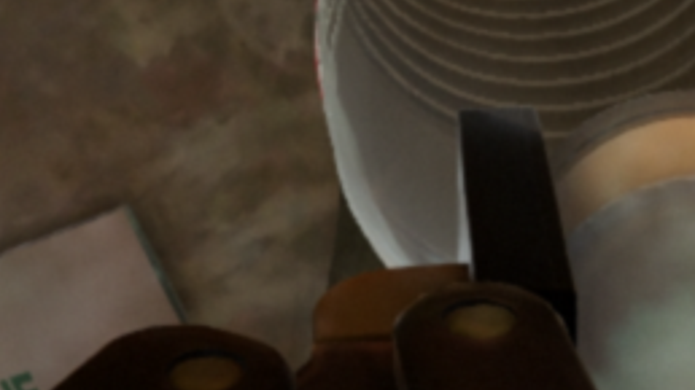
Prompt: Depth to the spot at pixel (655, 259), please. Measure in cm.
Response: 15.2 centimeters.

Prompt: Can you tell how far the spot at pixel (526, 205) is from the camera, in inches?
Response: 5.9 inches.

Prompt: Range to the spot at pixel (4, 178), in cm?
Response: 56.1 centimeters.

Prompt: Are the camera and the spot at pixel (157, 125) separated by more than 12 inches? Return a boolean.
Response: True

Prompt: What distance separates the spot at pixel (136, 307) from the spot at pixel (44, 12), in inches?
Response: 3.8 inches.

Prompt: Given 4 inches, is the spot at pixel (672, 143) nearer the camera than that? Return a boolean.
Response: False

